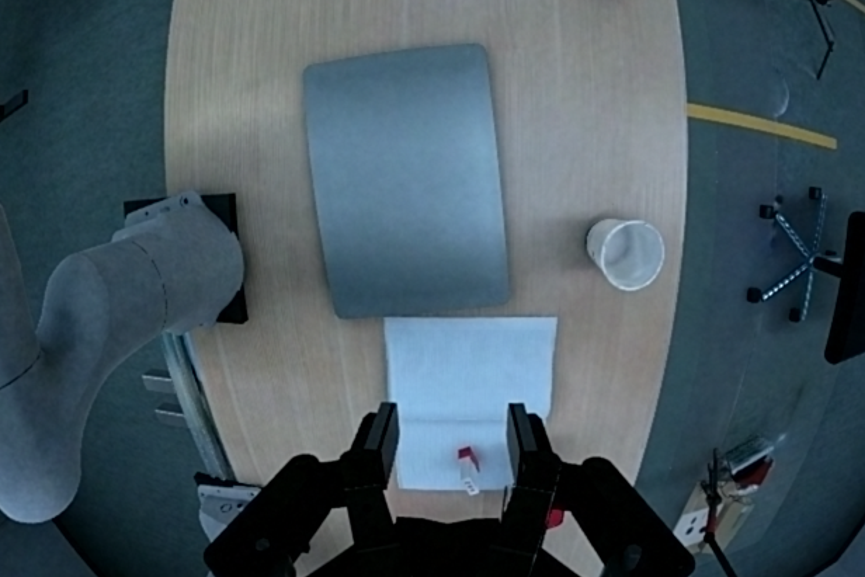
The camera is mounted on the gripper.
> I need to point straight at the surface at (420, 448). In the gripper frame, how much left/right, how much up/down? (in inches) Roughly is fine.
2 in left, 11 in down
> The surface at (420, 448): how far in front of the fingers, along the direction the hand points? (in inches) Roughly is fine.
12 in
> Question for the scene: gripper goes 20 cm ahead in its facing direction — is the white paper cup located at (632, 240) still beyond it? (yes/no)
Yes
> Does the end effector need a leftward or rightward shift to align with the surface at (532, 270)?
Right
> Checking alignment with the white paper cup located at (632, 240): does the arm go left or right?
Right
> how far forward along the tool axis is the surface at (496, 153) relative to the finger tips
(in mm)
287 mm
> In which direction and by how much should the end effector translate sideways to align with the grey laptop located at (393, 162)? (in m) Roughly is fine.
0.07 m left
